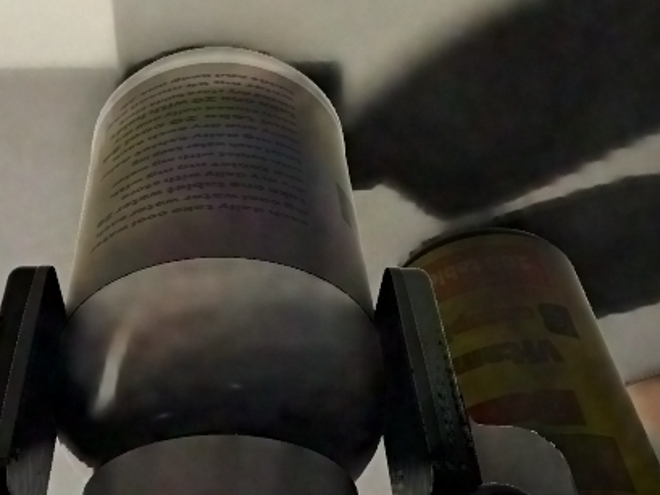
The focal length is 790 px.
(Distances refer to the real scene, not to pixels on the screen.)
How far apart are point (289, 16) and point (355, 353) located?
2.96 inches

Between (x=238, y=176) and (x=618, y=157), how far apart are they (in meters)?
0.105

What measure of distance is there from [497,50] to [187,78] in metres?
0.066

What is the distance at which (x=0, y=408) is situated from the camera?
0.101 meters

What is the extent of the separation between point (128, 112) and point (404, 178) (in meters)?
0.072

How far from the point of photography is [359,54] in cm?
16.8

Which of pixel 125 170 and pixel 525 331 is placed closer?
pixel 125 170

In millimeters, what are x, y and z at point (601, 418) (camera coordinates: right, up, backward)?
(54, -34, -170)

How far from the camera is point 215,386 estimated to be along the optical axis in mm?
108

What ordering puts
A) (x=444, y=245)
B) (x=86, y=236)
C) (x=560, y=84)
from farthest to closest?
1. (x=444, y=245)
2. (x=560, y=84)
3. (x=86, y=236)

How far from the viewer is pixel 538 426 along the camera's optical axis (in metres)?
0.167

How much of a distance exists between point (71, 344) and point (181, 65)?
6.3 centimetres

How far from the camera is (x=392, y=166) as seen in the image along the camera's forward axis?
0.628ft

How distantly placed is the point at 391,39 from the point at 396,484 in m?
0.090

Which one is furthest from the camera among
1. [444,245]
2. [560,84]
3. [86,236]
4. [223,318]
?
[444,245]

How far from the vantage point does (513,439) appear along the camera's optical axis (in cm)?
11.0

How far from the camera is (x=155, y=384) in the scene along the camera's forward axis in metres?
0.108

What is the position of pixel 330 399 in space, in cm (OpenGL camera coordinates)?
(0.0, -2.2, -11.5)

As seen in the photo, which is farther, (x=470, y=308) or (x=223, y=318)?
(x=470, y=308)

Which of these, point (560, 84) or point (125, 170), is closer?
point (125, 170)

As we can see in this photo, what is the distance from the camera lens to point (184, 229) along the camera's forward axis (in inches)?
4.78

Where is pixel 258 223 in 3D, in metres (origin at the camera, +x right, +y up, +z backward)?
(-0.011, 0.004, -0.124)

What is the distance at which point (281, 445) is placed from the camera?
107mm
